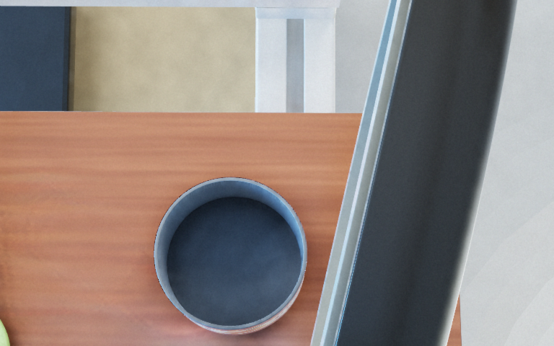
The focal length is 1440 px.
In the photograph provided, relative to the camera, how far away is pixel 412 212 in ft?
1.00

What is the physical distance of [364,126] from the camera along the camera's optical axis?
0.51 metres

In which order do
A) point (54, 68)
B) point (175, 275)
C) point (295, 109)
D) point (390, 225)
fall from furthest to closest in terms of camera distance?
point (54, 68) > point (295, 109) > point (175, 275) > point (390, 225)

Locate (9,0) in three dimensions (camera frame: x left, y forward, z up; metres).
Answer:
(0.122, 0.657, 0.079)

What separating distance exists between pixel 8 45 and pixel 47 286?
634 mm

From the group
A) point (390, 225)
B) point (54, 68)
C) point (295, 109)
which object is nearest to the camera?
point (390, 225)

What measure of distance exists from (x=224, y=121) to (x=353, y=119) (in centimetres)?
5.9

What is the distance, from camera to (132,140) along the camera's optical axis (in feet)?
2.16

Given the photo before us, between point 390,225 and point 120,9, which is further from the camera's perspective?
point 120,9

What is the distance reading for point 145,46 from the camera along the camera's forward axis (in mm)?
1286

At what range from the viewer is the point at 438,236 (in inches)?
12.14

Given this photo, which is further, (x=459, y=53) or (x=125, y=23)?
(x=125, y=23)

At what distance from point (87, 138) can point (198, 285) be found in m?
0.09

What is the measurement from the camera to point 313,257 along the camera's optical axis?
2.137ft

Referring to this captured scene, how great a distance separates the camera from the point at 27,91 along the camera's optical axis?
124.2cm

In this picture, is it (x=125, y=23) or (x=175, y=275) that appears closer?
(x=175, y=275)

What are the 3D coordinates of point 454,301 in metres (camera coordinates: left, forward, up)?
(-0.039, 0.317, -0.028)

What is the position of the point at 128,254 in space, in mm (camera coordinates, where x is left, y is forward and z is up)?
(67, 652, -37)

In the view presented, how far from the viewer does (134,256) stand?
2.138 ft

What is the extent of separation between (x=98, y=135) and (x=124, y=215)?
3.9cm

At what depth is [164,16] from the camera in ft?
4.23

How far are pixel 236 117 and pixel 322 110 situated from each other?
45mm

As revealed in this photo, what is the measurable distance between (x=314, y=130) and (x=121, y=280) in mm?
111
